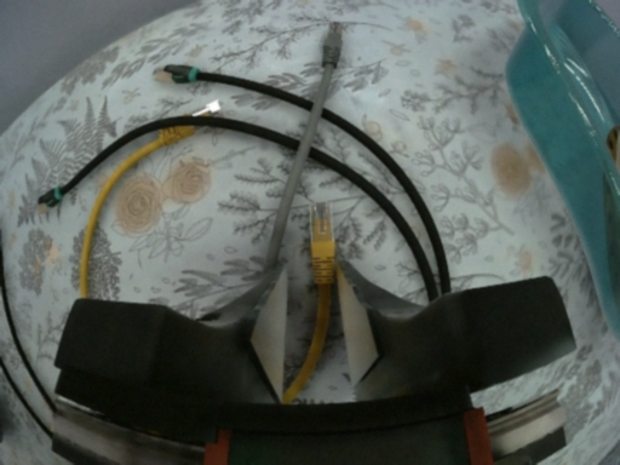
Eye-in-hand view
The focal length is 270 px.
### Along the viewing direction, how far away is the ethernet plug at (162, 75)?
1) 9.4 cm
2) 15.5 cm
2)

### How far forward of the tool tip is the black cable plug at (52, 197), along the tool axis?
1) 8.1 cm
2) 2.0 cm
3) 4.0 cm
3)

### For the next grasp on the black cable plug at (52, 197), shift left or shift right?
1) left
2) right
1)

